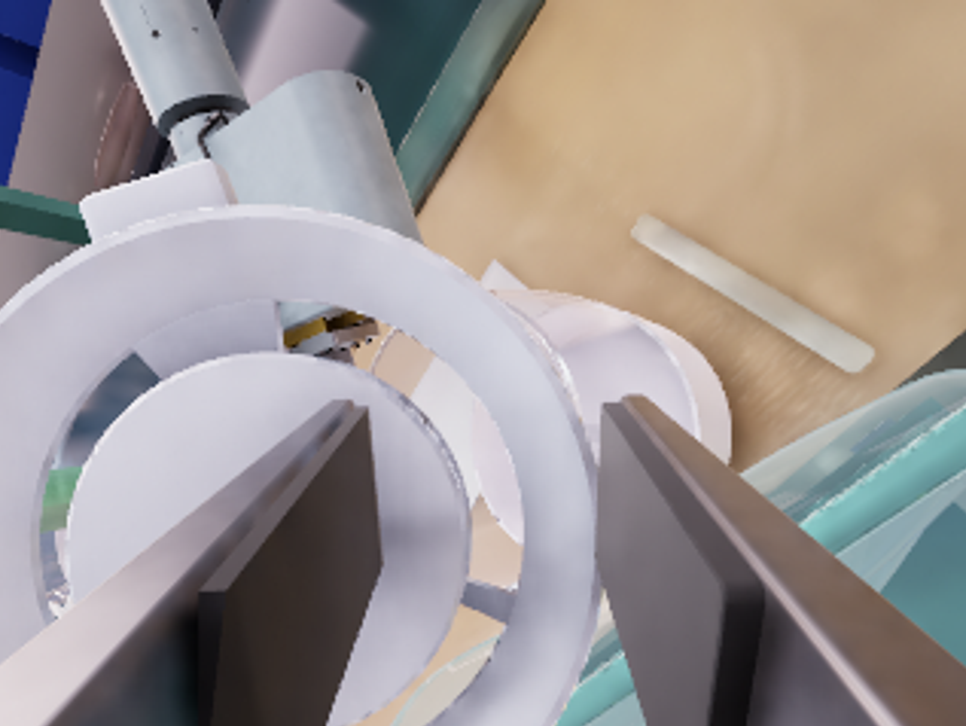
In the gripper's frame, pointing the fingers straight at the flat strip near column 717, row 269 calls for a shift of 13.7 cm right and 2.2 cm up.
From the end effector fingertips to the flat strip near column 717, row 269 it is 31.3 cm.
